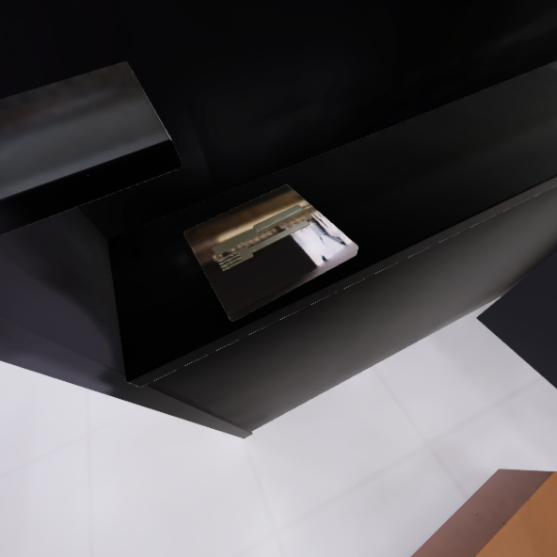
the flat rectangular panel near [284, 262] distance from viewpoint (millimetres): 317
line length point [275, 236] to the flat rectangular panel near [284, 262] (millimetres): 48
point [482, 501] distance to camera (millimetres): 662
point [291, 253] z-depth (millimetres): 326
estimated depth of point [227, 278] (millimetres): 310
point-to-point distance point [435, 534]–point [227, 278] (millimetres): 956
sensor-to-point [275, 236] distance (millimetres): 344
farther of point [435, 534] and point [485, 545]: point [435, 534]
